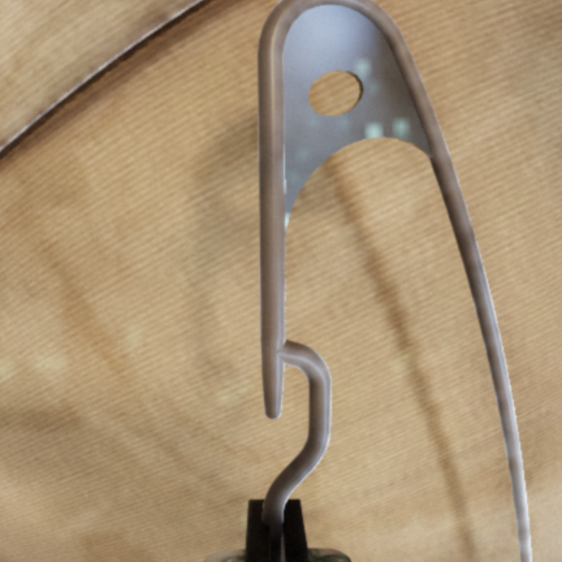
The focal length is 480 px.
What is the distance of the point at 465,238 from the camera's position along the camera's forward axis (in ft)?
0.48

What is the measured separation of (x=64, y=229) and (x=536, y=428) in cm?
26.3

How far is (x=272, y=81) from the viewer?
111 mm

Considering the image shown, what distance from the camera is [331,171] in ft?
0.63

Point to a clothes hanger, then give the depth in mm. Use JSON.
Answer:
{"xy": [389, 106], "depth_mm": 128}

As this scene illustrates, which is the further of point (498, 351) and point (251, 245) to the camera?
point (251, 245)

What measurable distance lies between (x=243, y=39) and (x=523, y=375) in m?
0.20

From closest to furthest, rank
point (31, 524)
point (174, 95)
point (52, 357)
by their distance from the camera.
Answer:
1. point (174, 95)
2. point (52, 357)
3. point (31, 524)

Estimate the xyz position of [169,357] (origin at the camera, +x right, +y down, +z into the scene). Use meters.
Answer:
(-0.051, 0.035, 0.217)

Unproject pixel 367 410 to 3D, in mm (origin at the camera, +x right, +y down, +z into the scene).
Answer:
(42, 62, 226)

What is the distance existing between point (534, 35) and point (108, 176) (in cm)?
19.2

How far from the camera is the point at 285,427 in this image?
0.748ft

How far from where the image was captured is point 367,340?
8.45 inches

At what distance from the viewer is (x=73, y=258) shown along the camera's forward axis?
0.673 ft

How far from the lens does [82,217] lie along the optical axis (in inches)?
7.86

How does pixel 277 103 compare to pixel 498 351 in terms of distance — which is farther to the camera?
pixel 498 351

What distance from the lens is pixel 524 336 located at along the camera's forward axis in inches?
8.46

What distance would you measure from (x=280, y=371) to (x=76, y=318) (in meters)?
0.13
